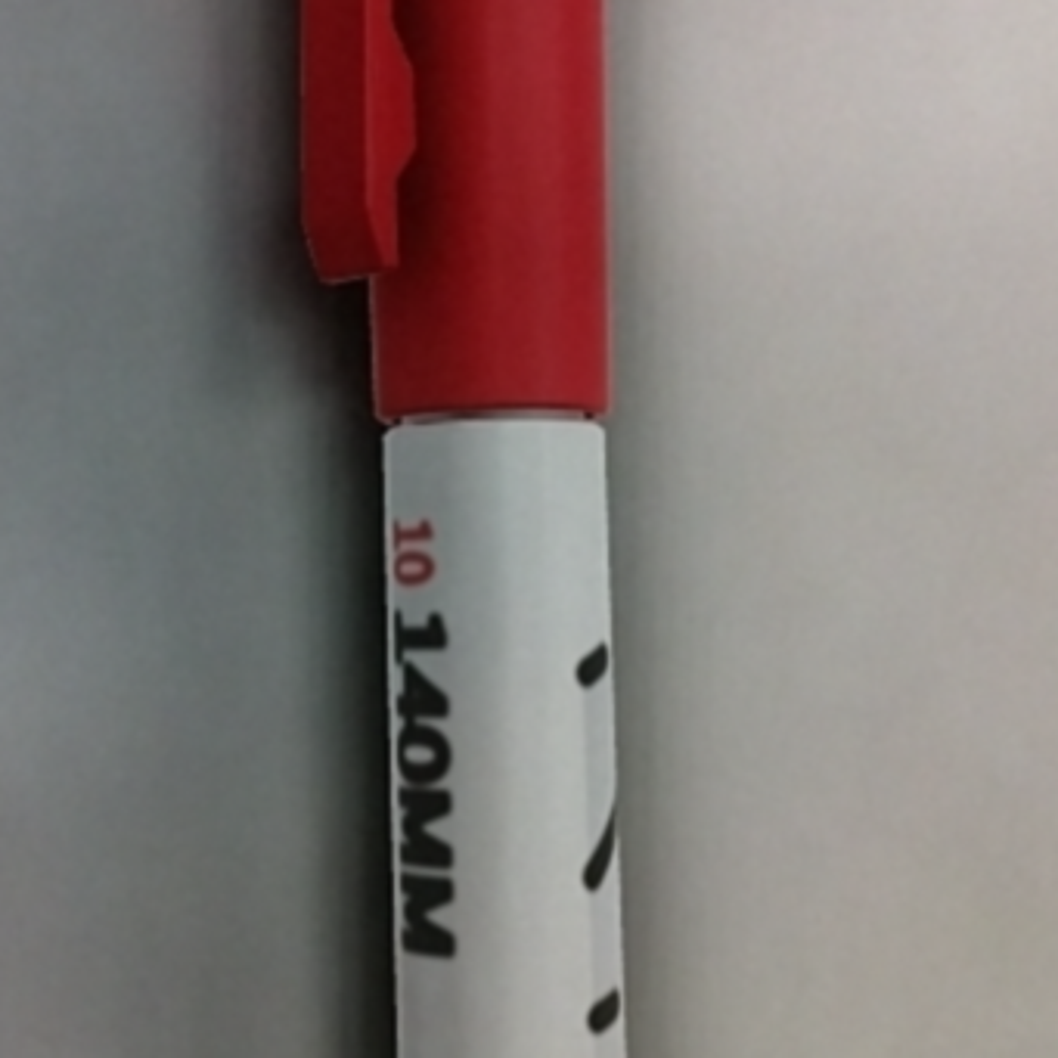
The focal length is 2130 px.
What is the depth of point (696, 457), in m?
0.104
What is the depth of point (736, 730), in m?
0.102
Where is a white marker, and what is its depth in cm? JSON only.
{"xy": [532, 622], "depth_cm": 9.2}
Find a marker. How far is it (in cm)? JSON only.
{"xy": [470, 268], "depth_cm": 9.3}
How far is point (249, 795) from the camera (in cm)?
10.2
